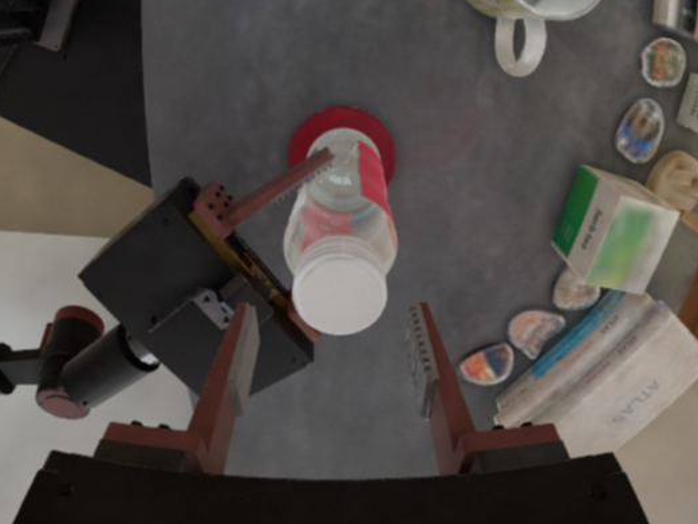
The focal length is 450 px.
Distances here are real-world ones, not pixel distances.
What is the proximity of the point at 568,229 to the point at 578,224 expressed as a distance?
1.5cm

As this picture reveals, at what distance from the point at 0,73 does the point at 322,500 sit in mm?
1035

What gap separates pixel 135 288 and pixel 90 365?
0.300 feet

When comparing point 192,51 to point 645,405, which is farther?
point 645,405

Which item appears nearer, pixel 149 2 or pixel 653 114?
pixel 149 2

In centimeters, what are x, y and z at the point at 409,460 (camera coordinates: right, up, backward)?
(8.3, -27.0, -56.3)

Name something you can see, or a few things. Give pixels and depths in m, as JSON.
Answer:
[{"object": "notched mottled slab", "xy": [525, 337], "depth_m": 0.448}, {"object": "green white box", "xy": [611, 236], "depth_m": 0.314}, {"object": "small mottled disc", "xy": [657, 60], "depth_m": 0.301}, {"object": "wooden figure mannequin", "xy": [671, 174], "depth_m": 0.338}]

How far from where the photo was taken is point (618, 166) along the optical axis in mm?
359

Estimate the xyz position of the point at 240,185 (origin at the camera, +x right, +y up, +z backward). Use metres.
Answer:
(-0.092, 0.064, -0.364)

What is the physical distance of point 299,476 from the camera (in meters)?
0.580

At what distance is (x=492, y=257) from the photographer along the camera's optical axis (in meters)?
0.405

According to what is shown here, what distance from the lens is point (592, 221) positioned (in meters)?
0.331

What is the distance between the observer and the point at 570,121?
13.31 inches

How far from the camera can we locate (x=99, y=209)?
46.00 inches

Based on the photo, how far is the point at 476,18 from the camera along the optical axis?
297 mm

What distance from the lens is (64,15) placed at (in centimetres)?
62.6

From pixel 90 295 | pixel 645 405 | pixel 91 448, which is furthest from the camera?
pixel 90 295

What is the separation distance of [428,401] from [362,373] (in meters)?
0.347
